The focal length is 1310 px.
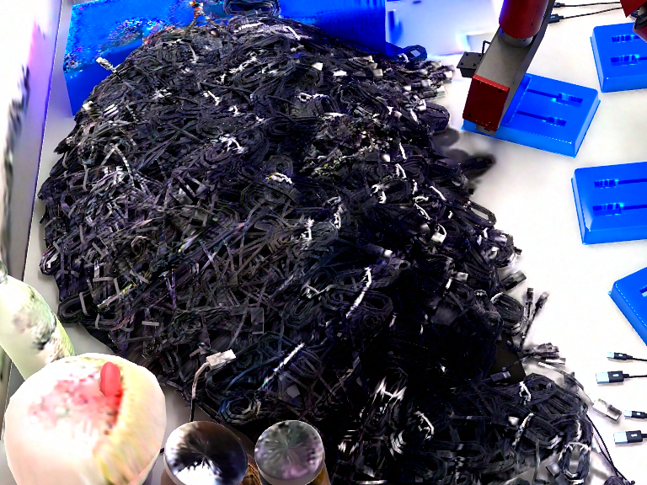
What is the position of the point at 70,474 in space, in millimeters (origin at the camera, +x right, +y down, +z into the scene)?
(-241, 221, 1252)

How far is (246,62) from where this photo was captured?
5.107ft

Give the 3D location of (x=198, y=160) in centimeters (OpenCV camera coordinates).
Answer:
(-14.0, -9.2, 146.9)

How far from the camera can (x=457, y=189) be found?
155.5cm

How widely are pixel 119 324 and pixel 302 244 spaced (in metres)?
0.236

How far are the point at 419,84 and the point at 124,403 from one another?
0.617 metres

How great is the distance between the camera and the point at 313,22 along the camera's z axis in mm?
1651

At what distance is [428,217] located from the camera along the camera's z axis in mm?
1436

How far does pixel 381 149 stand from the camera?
1.501m

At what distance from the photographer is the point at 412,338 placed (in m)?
1.373

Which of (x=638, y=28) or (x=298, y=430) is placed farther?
(x=638, y=28)

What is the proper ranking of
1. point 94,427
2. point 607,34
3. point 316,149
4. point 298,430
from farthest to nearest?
point 607,34, point 316,149, point 94,427, point 298,430

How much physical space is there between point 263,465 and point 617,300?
0.503m

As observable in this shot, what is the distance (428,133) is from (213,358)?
420mm

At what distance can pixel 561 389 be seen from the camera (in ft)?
4.550

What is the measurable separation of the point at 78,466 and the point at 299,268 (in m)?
0.318

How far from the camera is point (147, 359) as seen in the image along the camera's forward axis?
1.455 meters

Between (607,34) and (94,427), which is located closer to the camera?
(94,427)

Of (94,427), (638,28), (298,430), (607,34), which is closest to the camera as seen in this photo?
(298,430)

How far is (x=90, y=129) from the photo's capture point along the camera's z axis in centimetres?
156.2

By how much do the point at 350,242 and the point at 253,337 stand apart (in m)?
0.144

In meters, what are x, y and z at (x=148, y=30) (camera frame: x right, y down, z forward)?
(-0.222, -0.269, 1.668)

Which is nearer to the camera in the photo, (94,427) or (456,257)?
(94,427)
